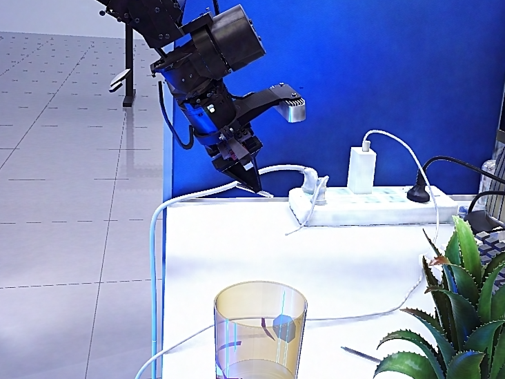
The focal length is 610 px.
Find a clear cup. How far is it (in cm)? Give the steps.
Position in the image: (260, 328)
Opposite edges: (214, 329), (304, 329)
Size in pixels = 304 − 214 = 90 px
True size ≈ 7.5 cm
Distance from the camera = focal length × true size / size in pixels = 610 × 7.5 / 90 = 50.8 cm
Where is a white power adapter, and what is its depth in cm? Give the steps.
Position in the image: (358, 160)
Opposite edges: (358, 194), (363, 151)
Size in pixels = √((363 − 358)² + (194 − 151)²) = 43 px
True size ≈ 7.1 cm
Distance from the camera = focal length × true size / size in pixels = 610 × 7.1 / 43 = 100.7 cm
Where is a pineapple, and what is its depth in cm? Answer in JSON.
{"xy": [479, 322], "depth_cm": 29.5}
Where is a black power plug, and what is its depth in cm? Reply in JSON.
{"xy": [419, 189], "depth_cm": 97.8}
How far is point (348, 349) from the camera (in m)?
0.622
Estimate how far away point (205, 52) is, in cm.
65.4
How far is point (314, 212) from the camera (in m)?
0.928
